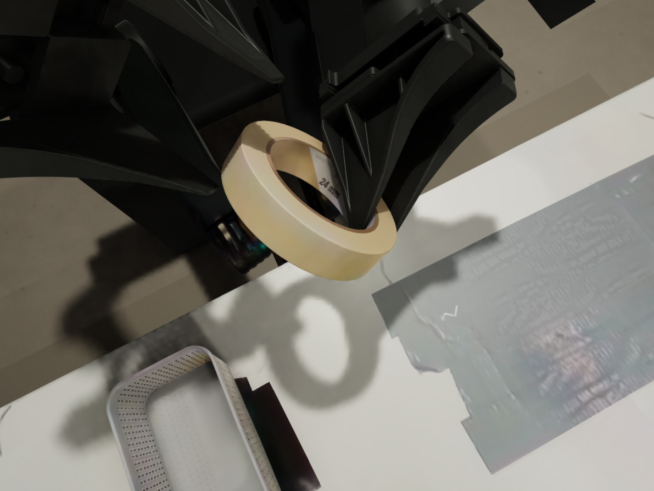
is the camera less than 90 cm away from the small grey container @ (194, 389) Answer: yes
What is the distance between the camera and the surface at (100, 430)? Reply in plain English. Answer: Depth: 39.4 cm.
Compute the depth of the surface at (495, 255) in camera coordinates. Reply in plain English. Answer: The depth is 42.3 cm.
